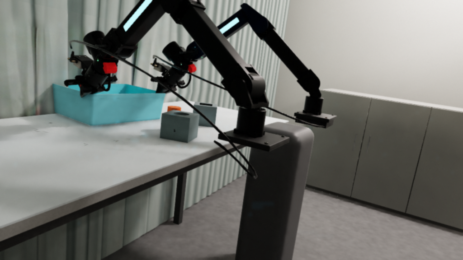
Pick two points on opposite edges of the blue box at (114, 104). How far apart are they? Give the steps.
Real span ≈ 37.7 cm
Opposite edges: (54, 104), (162, 104)
Span in pixels = 162 - 54 = 108 px
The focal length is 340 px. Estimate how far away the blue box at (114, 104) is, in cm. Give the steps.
Distance = focal length * real span / span in pixels = 340 * 37.7 / 108 = 118.7 cm
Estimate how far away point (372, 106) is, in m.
2.55
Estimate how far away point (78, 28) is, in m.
1.24
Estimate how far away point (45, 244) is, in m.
1.30
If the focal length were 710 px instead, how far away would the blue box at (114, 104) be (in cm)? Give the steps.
Distance = focal length * real span / span in pixels = 710 * 37.7 / 108 = 247.8 cm
